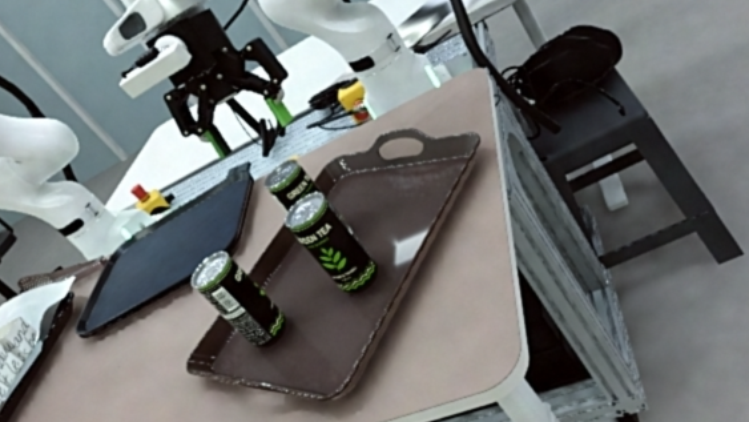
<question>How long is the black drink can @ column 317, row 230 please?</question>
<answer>approximately 12.6 centimeters</answer>
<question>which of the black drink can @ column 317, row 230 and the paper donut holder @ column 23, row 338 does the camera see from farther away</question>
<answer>the paper donut holder</answer>
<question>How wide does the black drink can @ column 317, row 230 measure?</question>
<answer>approximately 5.1 centimeters</answer>
